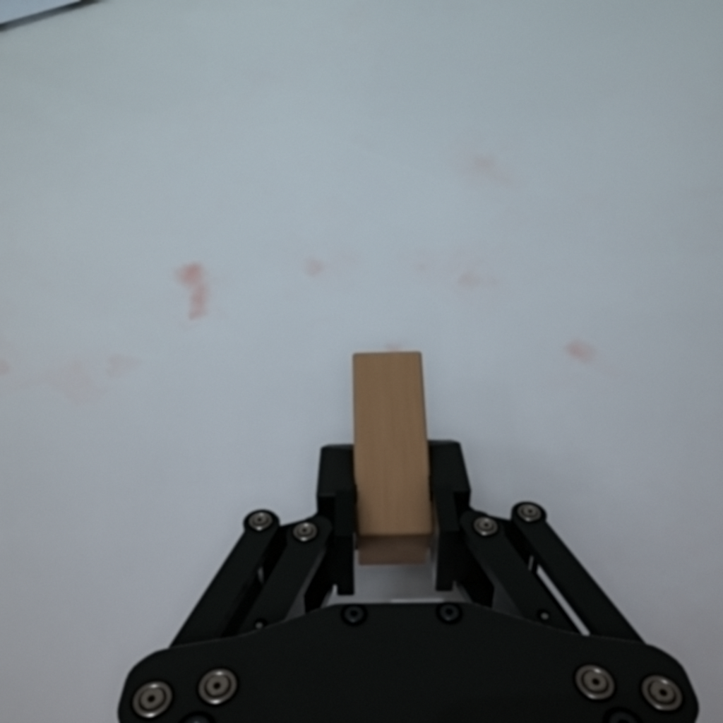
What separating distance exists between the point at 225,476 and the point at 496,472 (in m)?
0.08

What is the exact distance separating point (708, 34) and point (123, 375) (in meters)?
0.27

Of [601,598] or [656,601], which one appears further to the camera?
[656,601]

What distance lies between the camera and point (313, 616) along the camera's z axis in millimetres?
128

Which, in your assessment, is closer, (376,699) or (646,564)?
(376,699)

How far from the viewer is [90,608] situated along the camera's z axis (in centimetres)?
20.2

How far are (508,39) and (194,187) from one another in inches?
5.61

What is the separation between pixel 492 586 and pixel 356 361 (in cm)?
6.0

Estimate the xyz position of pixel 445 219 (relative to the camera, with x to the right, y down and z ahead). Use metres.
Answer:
(0.029, -0.050, 0.261)

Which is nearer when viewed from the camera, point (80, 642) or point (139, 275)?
point (80, 642)

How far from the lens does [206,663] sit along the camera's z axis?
121 millimetres

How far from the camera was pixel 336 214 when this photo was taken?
0.26 meters

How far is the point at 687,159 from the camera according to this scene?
272 mm

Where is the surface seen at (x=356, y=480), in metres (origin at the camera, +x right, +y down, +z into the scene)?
(-0.001, 0.026, 0.164)

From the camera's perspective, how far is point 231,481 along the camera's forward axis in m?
0.22

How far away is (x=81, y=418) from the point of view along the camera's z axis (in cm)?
22.8

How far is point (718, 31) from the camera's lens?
0.996 feet
